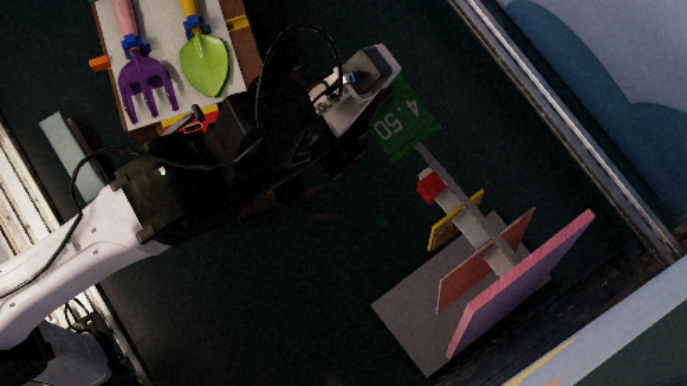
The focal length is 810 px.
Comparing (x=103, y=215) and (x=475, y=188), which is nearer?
(x=103, y=215)

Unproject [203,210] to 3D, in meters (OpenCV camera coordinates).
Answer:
(-0.118, 0.015, 0.687)

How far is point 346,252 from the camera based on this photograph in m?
1.196

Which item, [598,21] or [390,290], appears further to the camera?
[390,290]

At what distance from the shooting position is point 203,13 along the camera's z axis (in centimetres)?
123.4

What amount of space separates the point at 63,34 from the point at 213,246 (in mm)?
448

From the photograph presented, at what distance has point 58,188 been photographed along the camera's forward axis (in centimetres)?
125.8

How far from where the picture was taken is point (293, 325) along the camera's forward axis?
3.830 ft

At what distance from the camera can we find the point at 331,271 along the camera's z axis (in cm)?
118.8

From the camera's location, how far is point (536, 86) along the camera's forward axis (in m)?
1.165

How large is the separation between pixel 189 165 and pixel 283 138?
0.085 m

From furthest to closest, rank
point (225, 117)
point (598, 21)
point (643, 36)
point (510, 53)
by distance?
point (510, 53)
point (598, 21)
point (643, 36)
point (225, 117)

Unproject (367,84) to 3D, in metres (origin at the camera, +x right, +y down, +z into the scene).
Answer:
(0.021, -0.095, 0.706)

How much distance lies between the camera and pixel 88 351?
943 mm

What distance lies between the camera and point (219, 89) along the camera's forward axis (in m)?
1.179

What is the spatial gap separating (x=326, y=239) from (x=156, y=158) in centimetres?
54.7

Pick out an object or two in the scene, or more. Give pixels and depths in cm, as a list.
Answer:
- toy fork [140,68]: 119.0 cm
- green toy trowel [197,53]: 121.0 cm
- grey stapler [65,145]: 121.7 cm
- display stand [443,336]: 113.3 cm
- thin rectangular panel [457,279]: 90.3 cm

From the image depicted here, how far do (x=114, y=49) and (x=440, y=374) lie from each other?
0.678m
